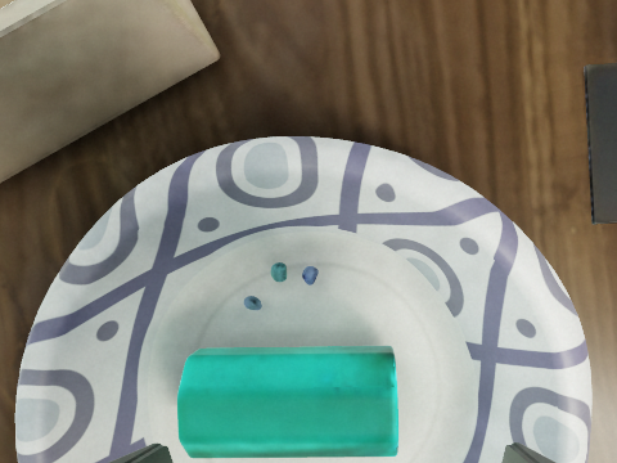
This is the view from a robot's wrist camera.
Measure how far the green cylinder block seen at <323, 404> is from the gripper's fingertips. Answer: I estimate 32 millimeters.
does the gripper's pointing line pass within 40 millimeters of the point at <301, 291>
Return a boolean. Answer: True
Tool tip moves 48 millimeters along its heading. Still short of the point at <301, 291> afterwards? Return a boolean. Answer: True
